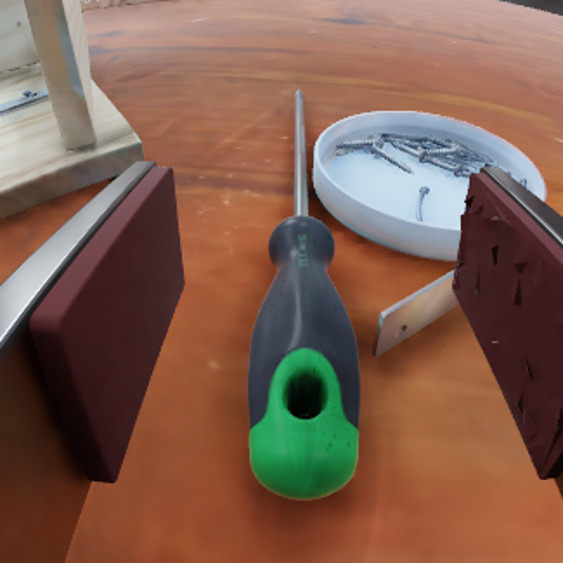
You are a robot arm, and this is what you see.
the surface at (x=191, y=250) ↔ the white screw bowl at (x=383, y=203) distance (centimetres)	7.5
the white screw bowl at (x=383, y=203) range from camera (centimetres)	18.5
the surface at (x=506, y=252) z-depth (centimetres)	5.8
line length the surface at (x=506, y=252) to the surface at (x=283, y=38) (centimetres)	36.0
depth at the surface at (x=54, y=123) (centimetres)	21.5
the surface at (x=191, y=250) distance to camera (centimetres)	16.8
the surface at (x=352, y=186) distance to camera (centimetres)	19.4
